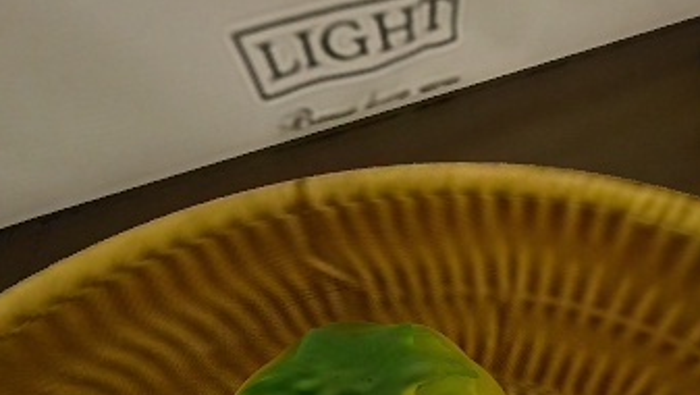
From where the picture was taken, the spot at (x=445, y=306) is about 5.9 inches away.
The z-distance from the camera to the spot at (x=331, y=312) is 5.9 inches.
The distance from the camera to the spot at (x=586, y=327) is 5.3 inches.
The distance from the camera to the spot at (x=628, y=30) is 10.5 inches.
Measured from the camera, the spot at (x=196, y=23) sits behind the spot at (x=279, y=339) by 2.2 inches.
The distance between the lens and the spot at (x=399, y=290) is 5.7 inches.
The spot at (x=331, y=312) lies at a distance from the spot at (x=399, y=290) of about 0.8 inches.
